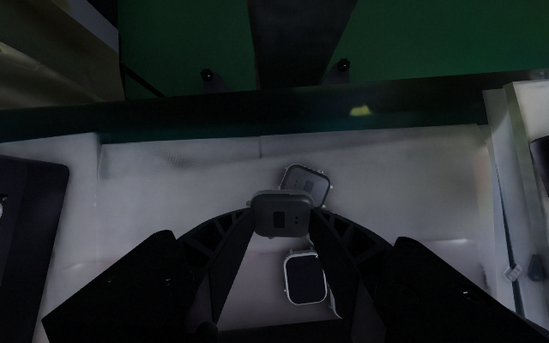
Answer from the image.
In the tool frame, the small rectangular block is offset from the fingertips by 24.5 cm to the right, 7.9 cm down and 3.8 cm forward.
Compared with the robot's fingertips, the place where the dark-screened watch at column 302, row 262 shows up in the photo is lower.
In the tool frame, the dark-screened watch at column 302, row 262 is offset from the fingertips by 1.9 cm to the right, 5.6 cm down and 1.3 cm forward.
